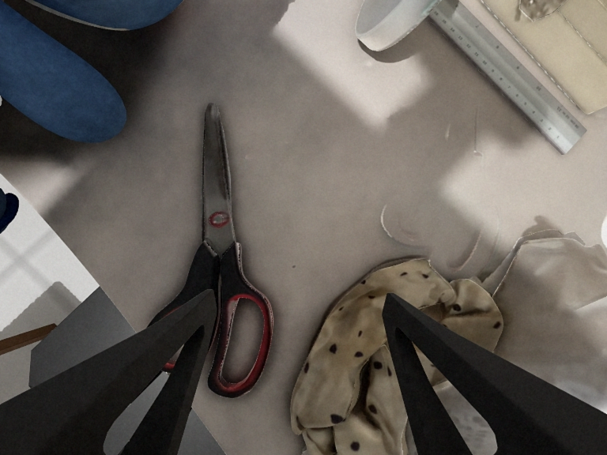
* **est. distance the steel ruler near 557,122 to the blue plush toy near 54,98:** 35.3 centimeters.
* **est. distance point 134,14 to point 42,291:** 116.5 centimeters.
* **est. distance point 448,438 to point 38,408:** 10.8 centimeters.
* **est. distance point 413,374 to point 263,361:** 11.1 centimeters.
